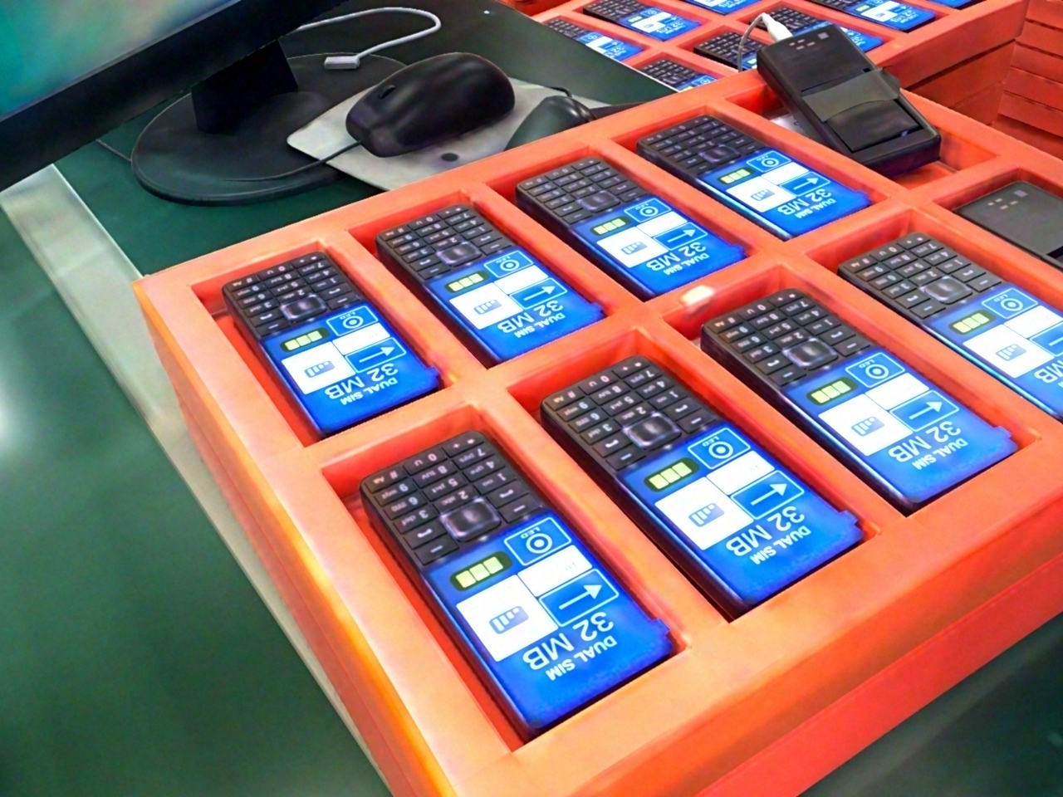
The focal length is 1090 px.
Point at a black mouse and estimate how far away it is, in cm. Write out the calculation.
Pixel: (471, 103)
Endpoints: (348, 132), (504, 73)
Apparent span = sqrt((504 - 348)^2 + (132 - 73)^2) = 167 px
Real span ≈ 10.9 cm
Distance from the camera = focal length * real span / apparent span = 1090 * 10.9 / 167 = 71.1 cm
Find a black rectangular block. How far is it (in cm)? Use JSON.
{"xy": [869, 111], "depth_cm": 52.2}
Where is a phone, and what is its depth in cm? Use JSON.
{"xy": [783, 66], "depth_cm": 55.9}
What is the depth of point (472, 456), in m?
0.36
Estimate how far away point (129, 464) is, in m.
0.50
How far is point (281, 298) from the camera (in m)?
0.44
